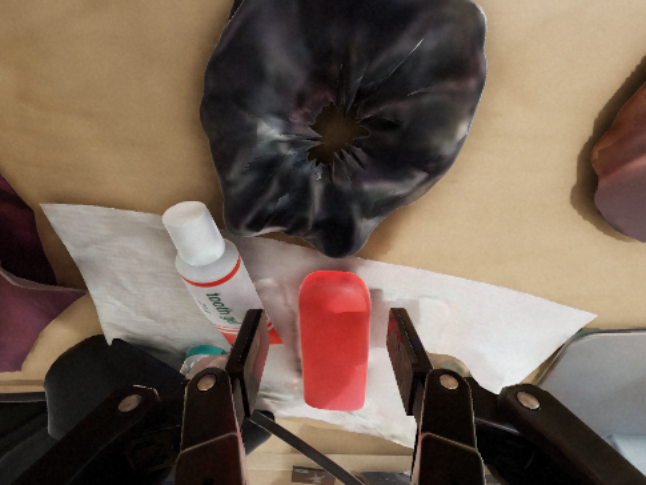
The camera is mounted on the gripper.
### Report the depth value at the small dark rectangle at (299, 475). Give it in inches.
Approx. 10.4 in.

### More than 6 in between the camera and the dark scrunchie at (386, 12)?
No.

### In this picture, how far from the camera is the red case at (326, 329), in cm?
Approx. 13.6 cm.

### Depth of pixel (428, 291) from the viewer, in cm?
Approx. 14.5 cm.

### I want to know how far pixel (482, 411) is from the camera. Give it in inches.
Approx. 2.8 in.

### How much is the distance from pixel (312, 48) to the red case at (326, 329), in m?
Approx. 0.112 m.

